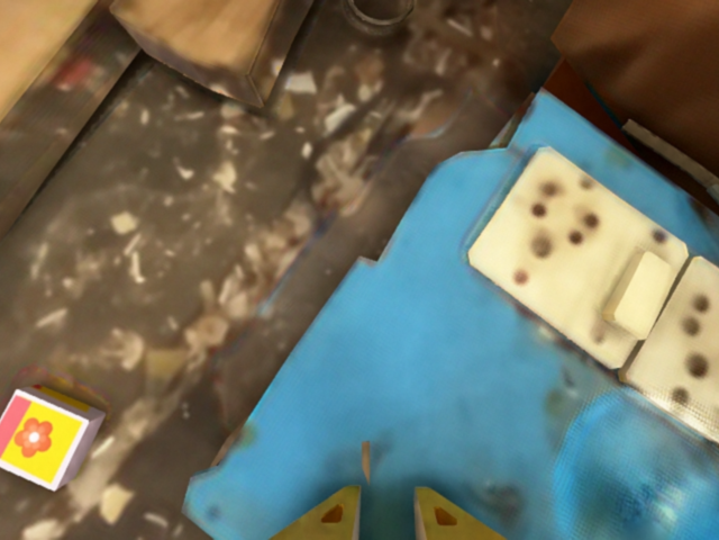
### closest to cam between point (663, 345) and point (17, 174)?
Point (663, 345)

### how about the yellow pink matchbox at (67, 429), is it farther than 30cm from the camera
No

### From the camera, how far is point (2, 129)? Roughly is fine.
Around 14cm

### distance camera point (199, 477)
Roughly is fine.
Around 10cm

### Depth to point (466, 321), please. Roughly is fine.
Around 11cm

